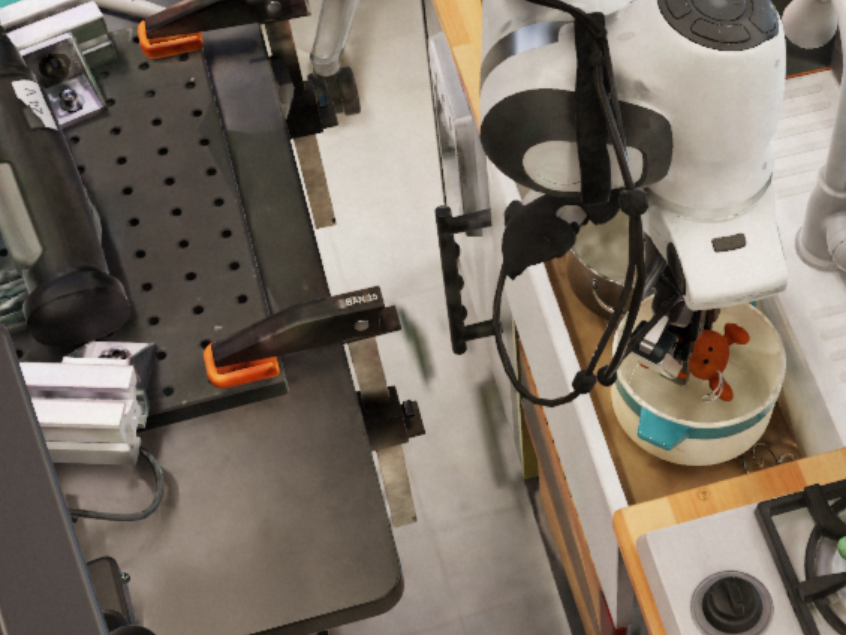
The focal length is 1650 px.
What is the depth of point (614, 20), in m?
0.93
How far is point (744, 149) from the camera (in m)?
0.96
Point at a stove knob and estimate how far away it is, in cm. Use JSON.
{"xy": [723, 607], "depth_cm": 99.4}
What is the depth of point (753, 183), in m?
1.00
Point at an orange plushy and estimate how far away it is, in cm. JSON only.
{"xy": [708, 355], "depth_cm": 117.0}
